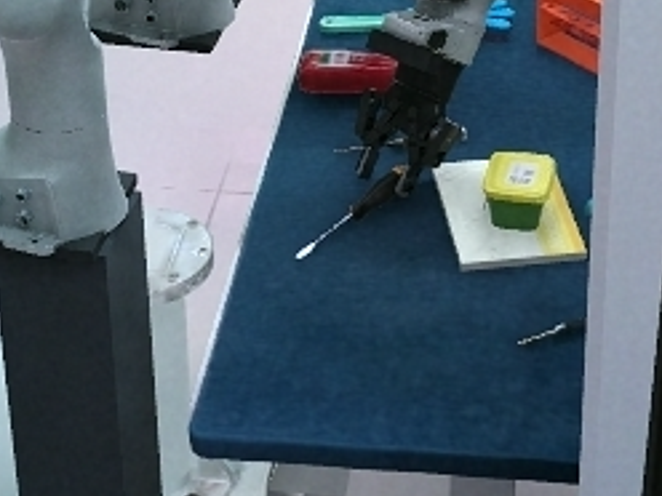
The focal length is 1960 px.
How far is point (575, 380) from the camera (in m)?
2.053
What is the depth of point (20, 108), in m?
2.204
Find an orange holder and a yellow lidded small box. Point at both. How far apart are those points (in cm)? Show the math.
Orange holder: at (548, 17), depth ~ 269.3 cm
Yellow lidded small box: at (503, 185), depth ~ 225.9 cm
Difference across the image ~ 21.2 cm
Depth difference = 269.3 - 225.9 = 43.4 cm
Straight-line distance = sqrt(difference across the image**2 + depth difference**2) = sqrt(21.2**2 + 43.4**2) = 48.3 cm
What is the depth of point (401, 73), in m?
2.309
